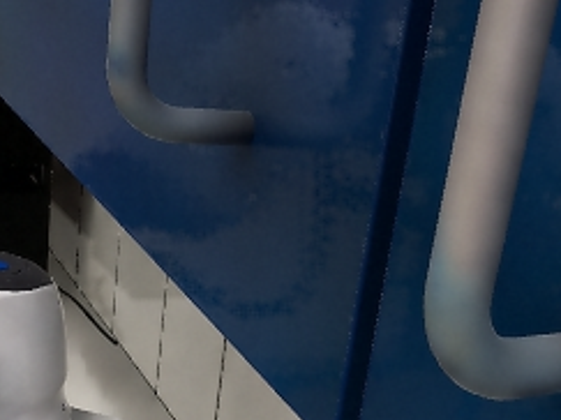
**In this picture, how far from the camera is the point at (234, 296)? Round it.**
8 in

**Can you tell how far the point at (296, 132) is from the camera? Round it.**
7 in

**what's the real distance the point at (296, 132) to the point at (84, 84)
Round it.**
6 in

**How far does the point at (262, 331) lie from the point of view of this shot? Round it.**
8 in

